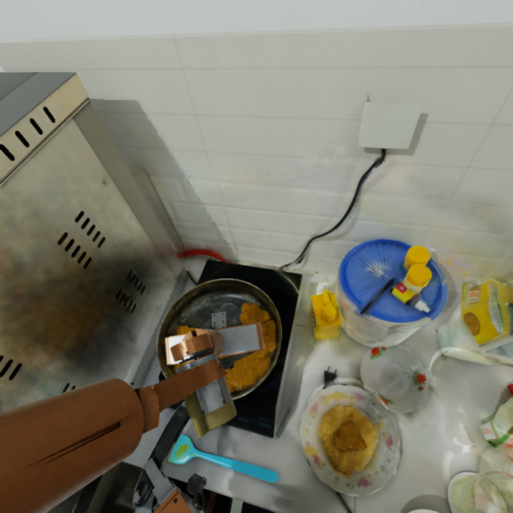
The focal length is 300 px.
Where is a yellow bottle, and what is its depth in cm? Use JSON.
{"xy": [322, 332], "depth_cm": 75.6}
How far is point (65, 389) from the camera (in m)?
0.56
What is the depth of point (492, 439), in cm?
60.5
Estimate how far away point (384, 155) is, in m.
0.55
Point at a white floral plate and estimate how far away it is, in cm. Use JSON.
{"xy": [388, 452], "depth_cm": 62.4}
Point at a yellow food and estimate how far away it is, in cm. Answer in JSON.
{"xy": [366, 426], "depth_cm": 66.2}
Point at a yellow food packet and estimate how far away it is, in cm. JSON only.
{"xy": [485, 311], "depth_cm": 62.1}
